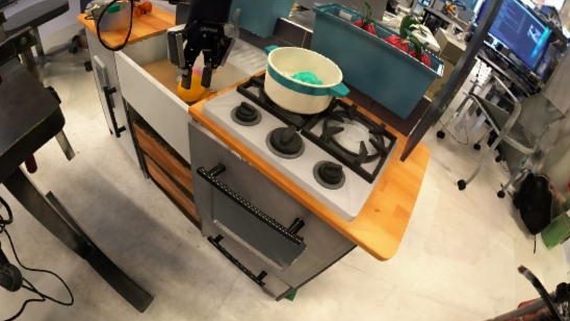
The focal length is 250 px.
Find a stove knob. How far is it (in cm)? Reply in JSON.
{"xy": [286, 140], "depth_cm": 34.9}
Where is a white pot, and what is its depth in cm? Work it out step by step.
Pixel: (281, 62)
Endpoints: (265, 79), (341, 79)
Size in the image = 341 - 265 = 76 px
True size ~ 12.2 cm
Distance = focal length * true size / size in the image = 250 * 12.2 / 76 = 40.1 cm
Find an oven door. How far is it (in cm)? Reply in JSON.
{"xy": [304, 253], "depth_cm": 43.4}
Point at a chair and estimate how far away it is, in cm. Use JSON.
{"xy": [534, 119], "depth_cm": 85.0}
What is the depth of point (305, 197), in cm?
33.5
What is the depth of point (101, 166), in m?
0.92
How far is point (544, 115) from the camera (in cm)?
80.4
